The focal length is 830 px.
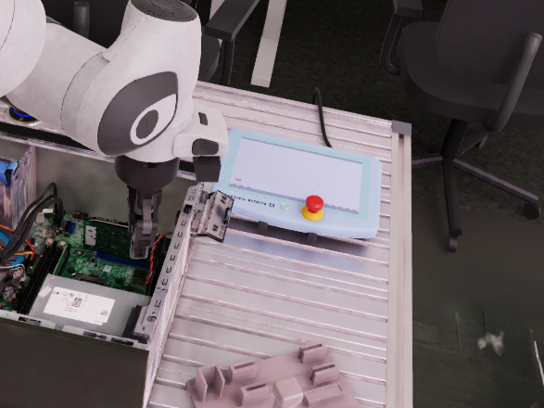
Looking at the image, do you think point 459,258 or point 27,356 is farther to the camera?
point 459,258

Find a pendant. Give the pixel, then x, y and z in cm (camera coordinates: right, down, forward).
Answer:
[335,191], at (11.1, -2.2, 146.0)

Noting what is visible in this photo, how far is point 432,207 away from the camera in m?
2.727

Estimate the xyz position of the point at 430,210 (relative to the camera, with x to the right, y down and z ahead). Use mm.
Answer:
(510, 21, 2712)

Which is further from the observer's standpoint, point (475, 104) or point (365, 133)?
point (475, 104)

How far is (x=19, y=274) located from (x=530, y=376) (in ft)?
5.050

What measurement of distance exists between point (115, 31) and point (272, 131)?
0.550m

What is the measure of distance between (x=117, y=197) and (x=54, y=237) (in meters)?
0.117

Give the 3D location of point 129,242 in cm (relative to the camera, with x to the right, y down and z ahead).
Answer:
(-21.6, 5.8, 125.7)

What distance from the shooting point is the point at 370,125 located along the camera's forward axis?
170.5cm

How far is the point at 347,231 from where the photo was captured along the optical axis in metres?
1.398

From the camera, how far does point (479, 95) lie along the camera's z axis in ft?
7.784

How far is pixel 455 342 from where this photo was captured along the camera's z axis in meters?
2.318

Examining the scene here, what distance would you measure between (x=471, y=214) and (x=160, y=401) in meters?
1.790

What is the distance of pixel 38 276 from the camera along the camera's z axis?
124.0 cm

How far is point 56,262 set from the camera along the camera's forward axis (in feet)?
4.124

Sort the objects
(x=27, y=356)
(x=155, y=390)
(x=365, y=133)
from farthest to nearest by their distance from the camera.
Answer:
(x=365, y=133) → (x=155, y=390) → (x=27, y=356)

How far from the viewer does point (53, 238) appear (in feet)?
4.269
